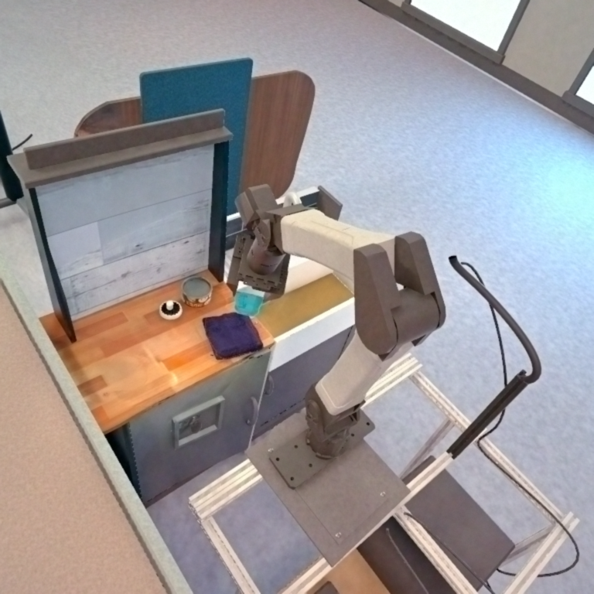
[INFO] the point at (x=378, y=429) depth: 153.9 centimeters
[INFO] sensor-to-patterned round tin at (x=199, y=285) distance: 105.9 centimeters
[INFO] viewer distance to the purple towel at (x=233, y=332): 101.3 centimeters
[INFO] Euclidean the purple towel at (x=233, y=332)–the patterned round tin at (x=199, y=285): 13.3 centimeters
[INFO] depth at the point at (x=97, y=242): 88.0 centimeters
[INFO] 3D distance between the point at (x=577, y=493) and the turquoise cup at (x=244, y=307): 126.5 centimeters
